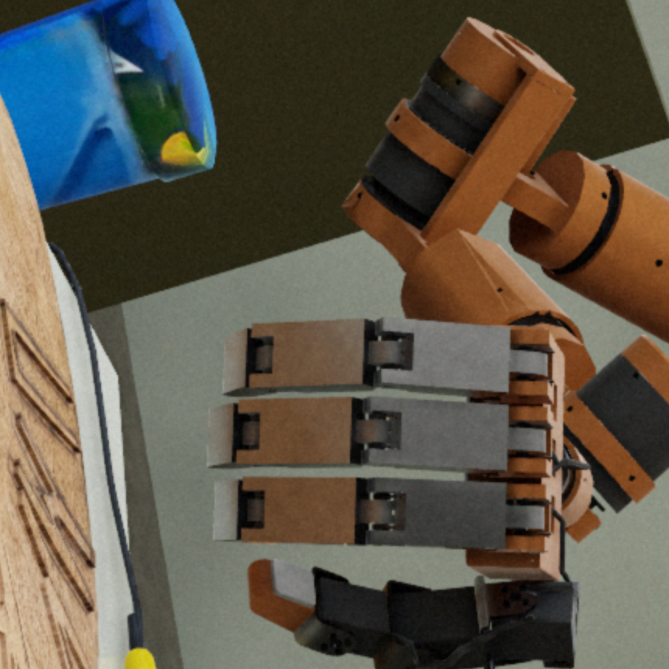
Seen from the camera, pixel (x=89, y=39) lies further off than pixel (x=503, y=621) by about 0.68 m.
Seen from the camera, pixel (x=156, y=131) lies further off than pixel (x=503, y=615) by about 0.68 m.
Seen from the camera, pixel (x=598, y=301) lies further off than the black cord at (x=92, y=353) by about 0.40 m.
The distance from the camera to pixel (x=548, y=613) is 1.81 m.
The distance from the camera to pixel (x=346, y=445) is 1.70 m.
